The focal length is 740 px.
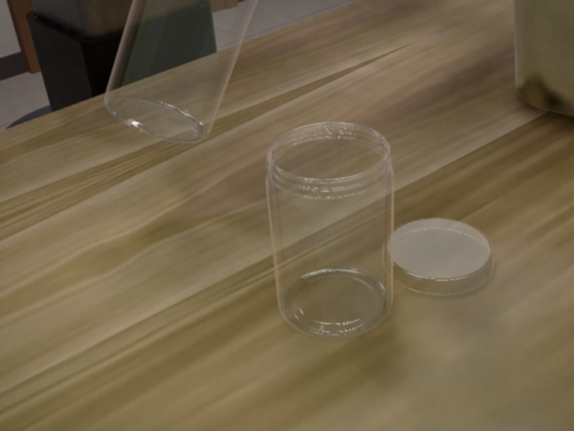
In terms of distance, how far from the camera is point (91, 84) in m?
0.788

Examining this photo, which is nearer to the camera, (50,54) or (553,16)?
(553,16)

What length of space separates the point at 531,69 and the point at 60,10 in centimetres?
49.0

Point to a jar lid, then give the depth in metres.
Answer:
[454,260], 0.455 metres

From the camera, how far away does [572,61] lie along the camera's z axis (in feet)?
1.942

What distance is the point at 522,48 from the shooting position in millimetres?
626

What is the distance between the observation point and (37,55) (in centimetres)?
87.5

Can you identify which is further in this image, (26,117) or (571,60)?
(26,117)

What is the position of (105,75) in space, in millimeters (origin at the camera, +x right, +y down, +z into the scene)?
(-192, -148, 780)

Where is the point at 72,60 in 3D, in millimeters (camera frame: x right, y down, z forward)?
(-233, -168, 799)

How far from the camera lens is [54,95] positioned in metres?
0.885

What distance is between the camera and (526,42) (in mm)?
617

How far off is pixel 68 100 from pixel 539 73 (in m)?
0.524

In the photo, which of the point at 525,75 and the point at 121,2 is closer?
the point at 525,75

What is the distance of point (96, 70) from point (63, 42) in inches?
2.31

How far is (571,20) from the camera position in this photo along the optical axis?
0.576 m

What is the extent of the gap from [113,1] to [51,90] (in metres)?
0.177

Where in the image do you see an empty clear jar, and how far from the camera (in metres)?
[325,218], 0.371 metres

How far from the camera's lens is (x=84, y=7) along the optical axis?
0.752 meters
